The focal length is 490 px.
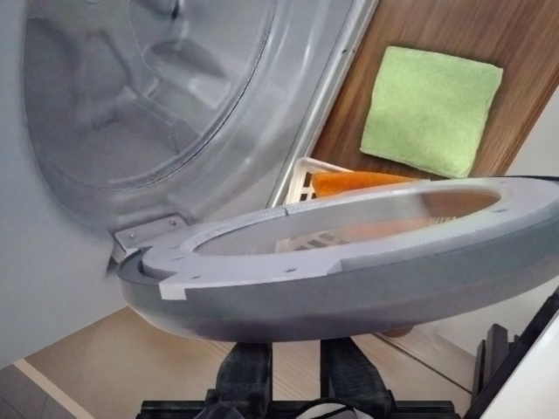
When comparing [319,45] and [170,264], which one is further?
[319,45]

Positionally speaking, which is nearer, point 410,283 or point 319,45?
point 410,283

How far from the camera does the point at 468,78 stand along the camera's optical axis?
1.392ft

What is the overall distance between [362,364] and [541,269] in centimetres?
7.0

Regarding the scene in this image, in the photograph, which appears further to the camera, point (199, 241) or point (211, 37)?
point (211, 37)

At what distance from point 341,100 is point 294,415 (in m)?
0.387

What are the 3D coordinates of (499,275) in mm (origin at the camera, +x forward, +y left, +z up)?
(161, -72, -22)

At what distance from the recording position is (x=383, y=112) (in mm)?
462

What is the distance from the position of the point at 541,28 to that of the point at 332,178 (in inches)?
8.31

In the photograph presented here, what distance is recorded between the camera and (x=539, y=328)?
1.187 ft

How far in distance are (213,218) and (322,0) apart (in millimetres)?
192

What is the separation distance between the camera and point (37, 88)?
34.2 centimetres

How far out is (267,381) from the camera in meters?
0.156

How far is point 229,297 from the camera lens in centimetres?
16.9

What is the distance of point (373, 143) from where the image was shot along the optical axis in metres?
0.473

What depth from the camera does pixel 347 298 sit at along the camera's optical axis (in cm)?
15.7

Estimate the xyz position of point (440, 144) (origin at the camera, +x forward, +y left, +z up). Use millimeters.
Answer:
(445, -146, 59)
